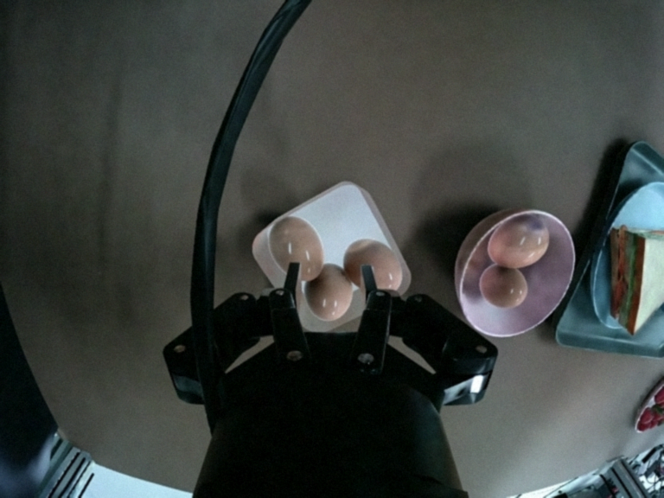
Query: The surface at x=39, y=420: less than 200 mm from camera?
Result: no
Query: The surface at x=161, y=245: less than 190 mm from camera?
Result: no
Query: The egg at x=328, y=290: less than 200 mm from camera?
Result: no
Query: The surface at x=84, y=286: less than 130 mm from camera?
Result: no
Query: The surface at x=426, y=107: less than 100 mm from camera?
Result: no
Query: The surface at x=209, y=314: less than 200 mm from camera?
Result: yes
